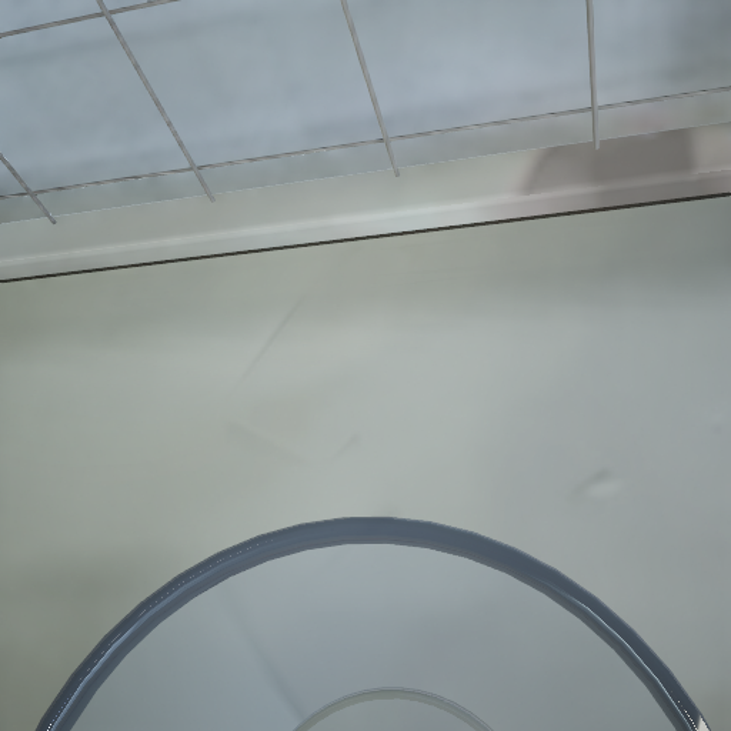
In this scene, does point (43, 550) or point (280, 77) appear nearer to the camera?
point (43, 550)

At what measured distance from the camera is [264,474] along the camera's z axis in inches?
9.79

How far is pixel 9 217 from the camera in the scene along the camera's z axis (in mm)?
385

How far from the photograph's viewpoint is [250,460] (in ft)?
0.830

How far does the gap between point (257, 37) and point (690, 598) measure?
227 millimetres

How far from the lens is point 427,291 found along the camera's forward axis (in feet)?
0.890

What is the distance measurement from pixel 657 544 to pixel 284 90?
0.207 m

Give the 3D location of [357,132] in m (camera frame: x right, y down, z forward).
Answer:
(-0.003, -0.091, 0.326)

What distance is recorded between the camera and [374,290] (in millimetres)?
277

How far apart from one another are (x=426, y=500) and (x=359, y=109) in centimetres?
16.0

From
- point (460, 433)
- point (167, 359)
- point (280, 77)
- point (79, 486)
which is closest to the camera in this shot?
point (460, 433)

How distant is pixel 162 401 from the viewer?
10.81 inches

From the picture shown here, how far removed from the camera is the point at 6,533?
0.858ft

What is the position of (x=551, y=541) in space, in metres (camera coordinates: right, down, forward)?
(0.048, 0.045, 0.215)

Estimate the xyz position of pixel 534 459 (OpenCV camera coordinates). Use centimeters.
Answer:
(4.6, 2.6, 22.9)

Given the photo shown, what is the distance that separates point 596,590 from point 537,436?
4.6 centimetres

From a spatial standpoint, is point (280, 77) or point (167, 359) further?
point (280, 77)

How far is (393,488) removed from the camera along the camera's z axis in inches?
9.26

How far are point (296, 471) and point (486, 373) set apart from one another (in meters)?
0.063

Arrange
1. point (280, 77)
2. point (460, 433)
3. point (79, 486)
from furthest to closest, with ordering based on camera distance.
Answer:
1. point (280, 77)
2. point (79, 486)
3. point (460, 433)

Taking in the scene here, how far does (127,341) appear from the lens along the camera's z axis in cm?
29.4

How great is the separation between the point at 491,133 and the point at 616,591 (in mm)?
186

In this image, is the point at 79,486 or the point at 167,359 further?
the point at 167,359
